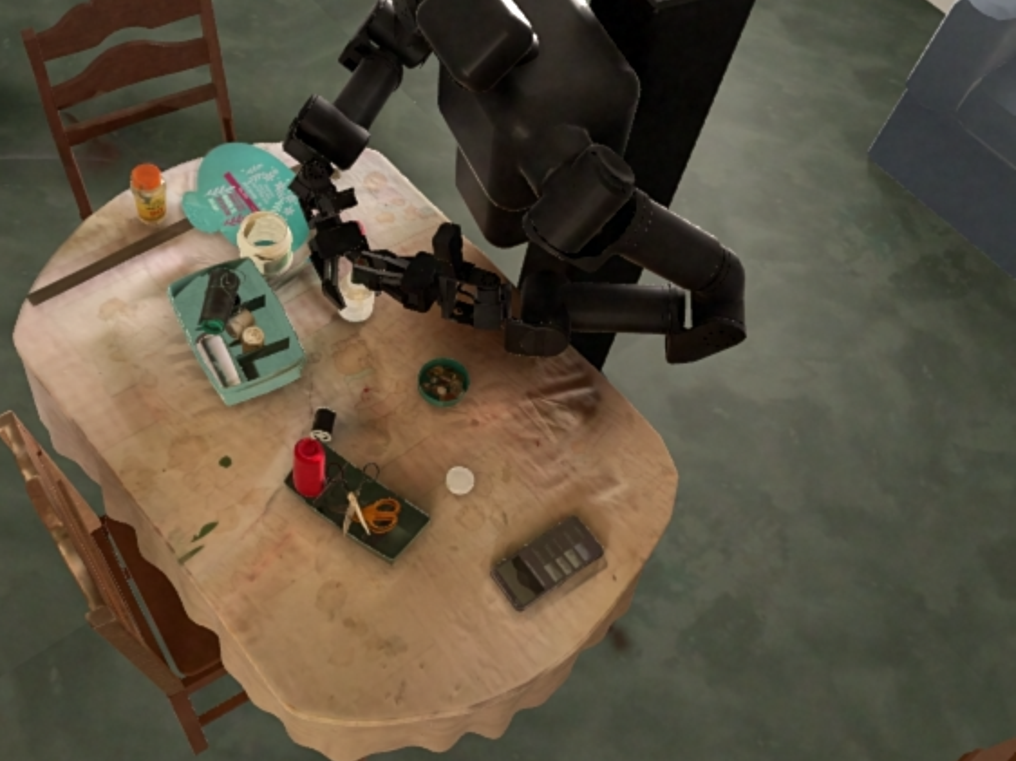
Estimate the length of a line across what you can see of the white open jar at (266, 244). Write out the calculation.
Physical span ≈ 8.7 cm
Edges: (238, 244), (291, 244)
Span in the image = 291 - 238 = 53 px
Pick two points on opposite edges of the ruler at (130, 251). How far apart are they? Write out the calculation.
Physical span ≈ 30.4 cm
Edges: (29, 301), (191, 222)
Span in the image = sqrt((191 - 29)^2 + (301 - 222)^2) = 180 px
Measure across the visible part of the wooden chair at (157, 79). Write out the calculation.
Physical span ≈ 37.2 cm
Edges: (47, 118), (222, 57)
Span in the image = sqrt((222 - 47)^2 + (118 - 57)^2) = 185 px
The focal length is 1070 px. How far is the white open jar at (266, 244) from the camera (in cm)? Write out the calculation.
Depth = focal length * physical span / span in the image = 1070 * 8.7 / 53 = 175.6 cm
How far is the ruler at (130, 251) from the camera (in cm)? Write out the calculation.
Depth = focal length * physical span / span in the image = 1070 * 30.4 / 180 = 180.7 cm
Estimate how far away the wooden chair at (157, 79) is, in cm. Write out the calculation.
Depth = focal length * physical span / span in the image = 1070 * 37.2 / 185 = 215.2 cm
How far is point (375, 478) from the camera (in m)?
1.621
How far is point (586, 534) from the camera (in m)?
1.625
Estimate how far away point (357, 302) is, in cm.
175.2
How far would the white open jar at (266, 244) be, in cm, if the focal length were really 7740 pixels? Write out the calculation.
Depth = focal length * physical span / span in the image = 7740 * 8.7 / 53 = 1270.5 cm
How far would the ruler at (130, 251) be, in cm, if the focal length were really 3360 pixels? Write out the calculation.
Depth = focal length * physical span / span in the image = 3360 * 30.4 / 180 = 567.5 cm
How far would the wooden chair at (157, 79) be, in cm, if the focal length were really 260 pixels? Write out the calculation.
Depth = focal length * physical span / span in the image = 260 * 37.2 / 185 = 52.3 cm
